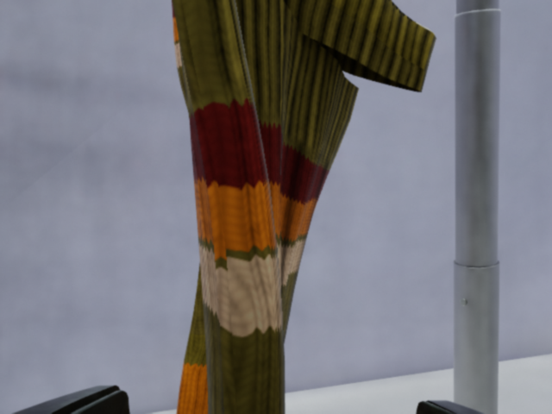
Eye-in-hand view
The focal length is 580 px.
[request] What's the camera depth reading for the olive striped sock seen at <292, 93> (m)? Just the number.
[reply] 0.088
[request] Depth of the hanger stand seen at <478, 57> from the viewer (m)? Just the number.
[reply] 0.285
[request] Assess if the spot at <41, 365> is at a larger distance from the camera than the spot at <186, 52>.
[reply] Yes
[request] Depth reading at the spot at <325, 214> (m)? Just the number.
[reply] 0.609
